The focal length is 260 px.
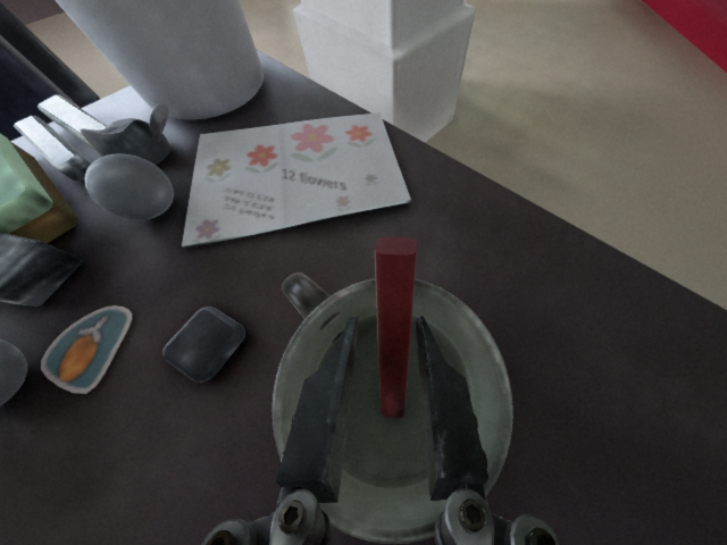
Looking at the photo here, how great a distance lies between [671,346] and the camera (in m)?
0.174

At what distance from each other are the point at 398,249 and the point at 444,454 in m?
0.066

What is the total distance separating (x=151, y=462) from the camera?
0.617 feet

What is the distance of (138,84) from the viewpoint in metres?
0.310

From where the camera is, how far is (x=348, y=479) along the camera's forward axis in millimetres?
135

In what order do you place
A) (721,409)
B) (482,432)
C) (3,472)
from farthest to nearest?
(3,472), (721,409), (482,432)

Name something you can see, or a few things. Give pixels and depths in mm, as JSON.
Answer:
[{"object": "dark red bar", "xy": [387, 298], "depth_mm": 110}, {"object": "small grey block", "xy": [18, 281], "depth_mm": 232}, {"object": "grey ball", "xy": [140, 190], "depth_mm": 242}, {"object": "sticker", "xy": [83, 361], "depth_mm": 222}, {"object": "small grey container", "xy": [122, 140], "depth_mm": 285}, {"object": "white printed brochure", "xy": [231, 191], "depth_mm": 279}]

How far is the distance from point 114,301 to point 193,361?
0.342 ft

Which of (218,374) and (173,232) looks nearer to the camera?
(218,374)

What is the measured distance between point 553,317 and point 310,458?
0.210m

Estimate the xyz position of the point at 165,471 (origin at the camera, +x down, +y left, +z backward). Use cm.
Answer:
(12.7, 12.3, -18.5)

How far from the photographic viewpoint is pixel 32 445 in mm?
202

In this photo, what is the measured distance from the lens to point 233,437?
0.188 m

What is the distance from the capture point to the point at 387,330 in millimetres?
122

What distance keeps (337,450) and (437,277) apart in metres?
0.169

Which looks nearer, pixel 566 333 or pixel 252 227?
pixel 566 333

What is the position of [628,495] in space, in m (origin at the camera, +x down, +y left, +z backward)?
(0.138, -0.166, -0.144)

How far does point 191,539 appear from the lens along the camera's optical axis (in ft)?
0.549
